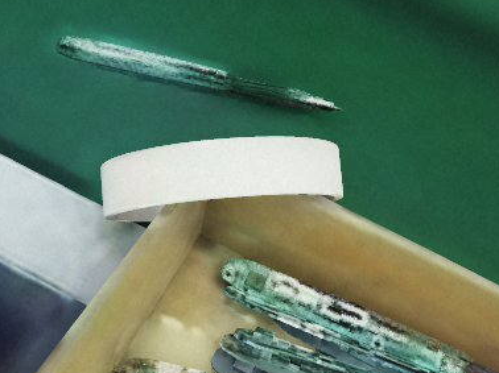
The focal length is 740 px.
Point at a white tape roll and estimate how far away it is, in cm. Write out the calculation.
Location: (258, 162)
Endpoints: (101, 188), (339, 163)
Span in the image = √((339 − 101)² + (188 − 163)²) = 239 px
Physical span ≈ 8.2 cm
Depth = focal length × physical span ÷ span in the image = 740 × 8.2 ÷ 239 = 25.4 cm
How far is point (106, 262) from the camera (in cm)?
28.4
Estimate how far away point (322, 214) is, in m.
0.251
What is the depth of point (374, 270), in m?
0.260
